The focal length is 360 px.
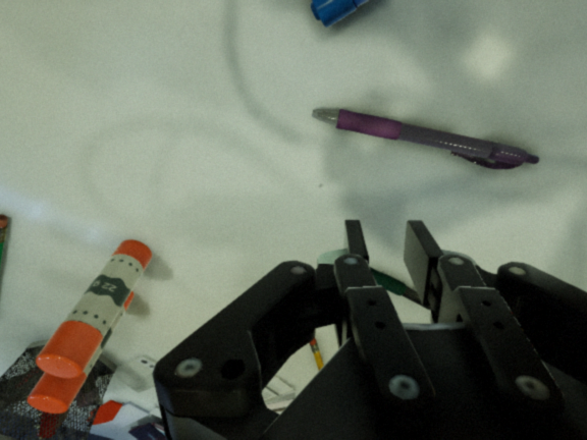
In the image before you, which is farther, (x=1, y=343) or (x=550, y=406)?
(x=1, y=343)

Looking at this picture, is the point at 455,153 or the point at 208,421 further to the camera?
the point at 455,153

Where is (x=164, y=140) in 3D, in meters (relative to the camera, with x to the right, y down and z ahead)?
(-0.083, -0.052, 0.242)

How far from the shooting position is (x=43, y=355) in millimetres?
223

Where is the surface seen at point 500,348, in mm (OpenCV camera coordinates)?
(46, 29, 76)

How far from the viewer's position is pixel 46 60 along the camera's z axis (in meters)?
0.219

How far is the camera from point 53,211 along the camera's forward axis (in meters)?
0.293

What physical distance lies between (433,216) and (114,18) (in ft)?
0.753

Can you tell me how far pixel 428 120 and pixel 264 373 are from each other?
0.174 meters

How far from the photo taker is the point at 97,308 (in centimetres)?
25.1

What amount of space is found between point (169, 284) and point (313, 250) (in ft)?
0.456

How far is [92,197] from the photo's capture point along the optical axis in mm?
279

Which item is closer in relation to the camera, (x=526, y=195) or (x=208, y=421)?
(x=208, y=421)

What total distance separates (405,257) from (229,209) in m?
0.147

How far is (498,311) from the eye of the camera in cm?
8.8

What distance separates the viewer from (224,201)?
267 mm

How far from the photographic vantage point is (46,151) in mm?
259
